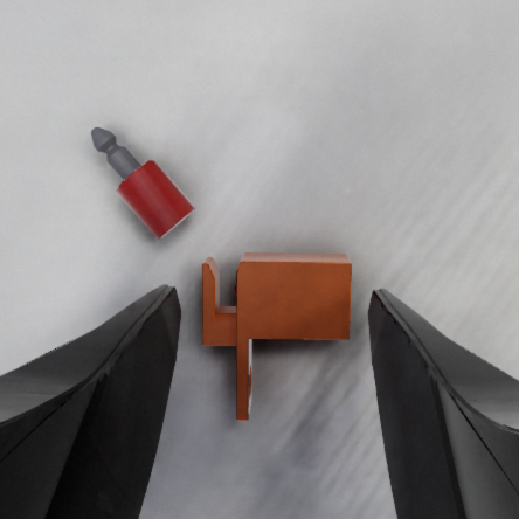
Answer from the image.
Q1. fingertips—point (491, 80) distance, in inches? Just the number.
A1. 3.1

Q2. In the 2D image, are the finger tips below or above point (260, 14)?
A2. below

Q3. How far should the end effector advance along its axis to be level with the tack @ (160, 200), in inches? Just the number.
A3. 0.8

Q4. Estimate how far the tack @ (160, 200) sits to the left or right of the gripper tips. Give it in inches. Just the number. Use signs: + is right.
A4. -1.1

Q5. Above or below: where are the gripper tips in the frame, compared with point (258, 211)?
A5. below

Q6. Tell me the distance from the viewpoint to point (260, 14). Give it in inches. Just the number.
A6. 6.2

